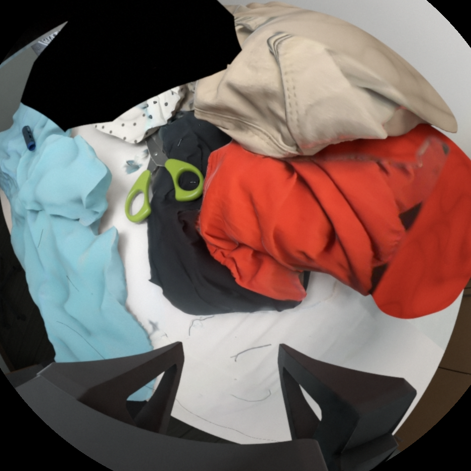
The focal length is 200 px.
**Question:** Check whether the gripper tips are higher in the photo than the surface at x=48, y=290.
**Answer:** no

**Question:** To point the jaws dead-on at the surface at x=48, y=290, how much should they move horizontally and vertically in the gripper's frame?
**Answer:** 24.6 cm to the left; 1.9 cm down

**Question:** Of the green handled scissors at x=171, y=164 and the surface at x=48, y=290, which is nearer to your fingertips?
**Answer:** green handled scissors

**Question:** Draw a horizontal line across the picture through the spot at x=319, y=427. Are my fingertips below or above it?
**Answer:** above

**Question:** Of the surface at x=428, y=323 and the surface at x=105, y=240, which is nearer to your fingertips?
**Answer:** surface at x=105, y=240

